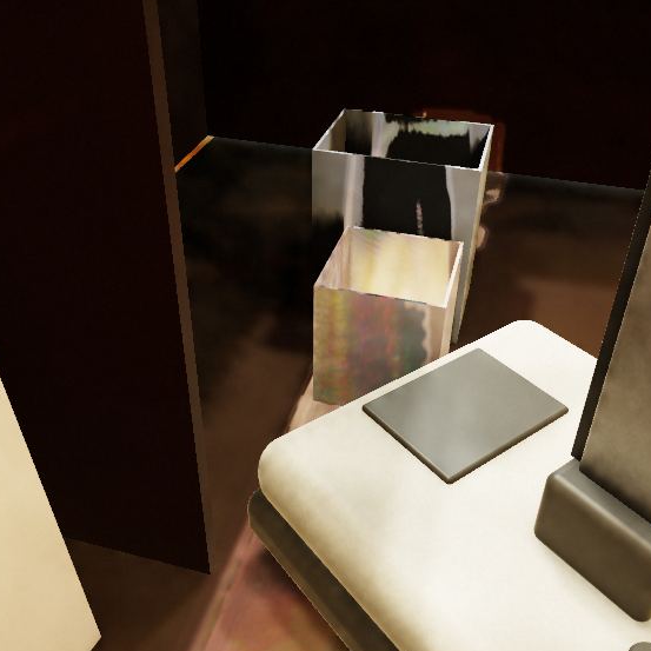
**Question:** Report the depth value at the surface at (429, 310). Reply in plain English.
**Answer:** From the lens, the surface at (429, 310) is about 1.04 metres away.

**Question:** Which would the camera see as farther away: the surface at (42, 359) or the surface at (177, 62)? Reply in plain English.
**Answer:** Given the surface at (42, 359) and the surface at (177, 62), the farther one from the lens is the surface at (177, 62).

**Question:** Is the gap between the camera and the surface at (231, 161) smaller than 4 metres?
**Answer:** Yep

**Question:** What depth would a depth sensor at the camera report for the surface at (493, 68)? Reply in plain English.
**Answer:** The surface at (493, 68) appears at a camera distance of 1.80 metres.

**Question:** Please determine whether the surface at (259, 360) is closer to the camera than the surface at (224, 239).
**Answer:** Yep

